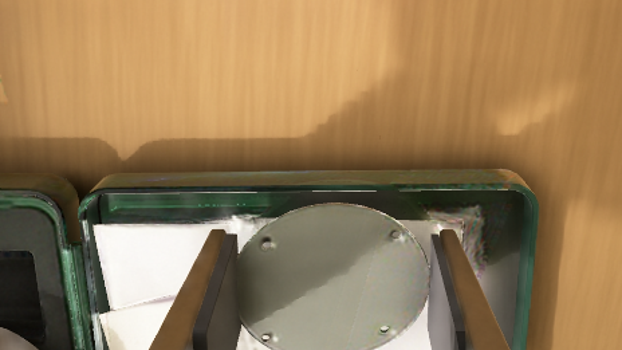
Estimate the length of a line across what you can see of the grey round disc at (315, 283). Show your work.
Real size ≈ 5.1 cm
Endpoints: (237, 290), (430, 274)
Size in pixels = √((430 − 237)² + (290 − 274)²) = 194 px
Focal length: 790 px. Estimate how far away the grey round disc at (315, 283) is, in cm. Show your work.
Depth = focal length × real size ÷ size in pixels = 790 × 5.1 ÷ 194 = 20.8 cm
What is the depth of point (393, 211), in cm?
23.2
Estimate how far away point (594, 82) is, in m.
0.229
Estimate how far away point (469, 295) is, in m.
0.177
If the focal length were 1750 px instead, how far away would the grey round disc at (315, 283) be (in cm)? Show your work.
Depth = focal length × real size ÷ size in pixels = 1750 × 5.1 ÷ 194 = 46.0 cm
